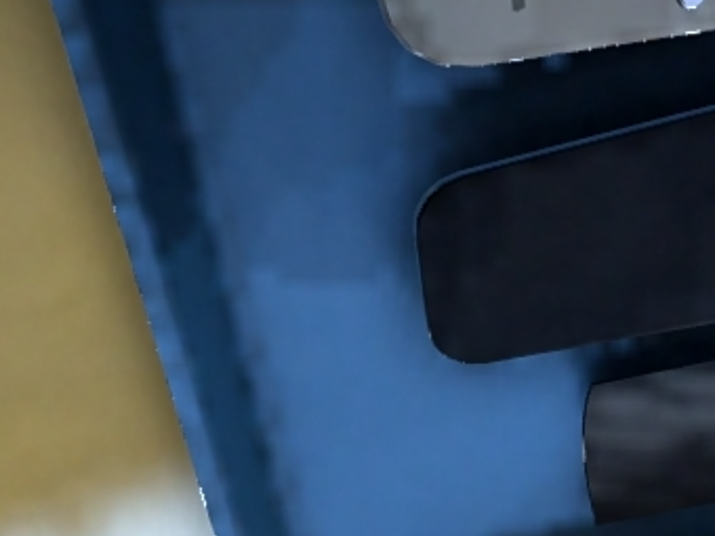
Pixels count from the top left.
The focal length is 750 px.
- depth reading for the spot at x=289, y=162: 5.4 in.
- estimated depth of the spot at x=621, y=442: 6.8 in.
- dist the spot at x=289, y=162 to the spot at x=621, y=442: 3.8 in.
- deeper object, the spot at x=568, y=522 vs the spot at x=690, y=135: The spot at x=568, y=522.
- the spot at x=667, y=232 camera depth: 5.4 in.
- the spot at x=575, y=289 depth estimate: 5.5 in.
- the spot at x=240, y=528 distance from lens: 5.8 in.
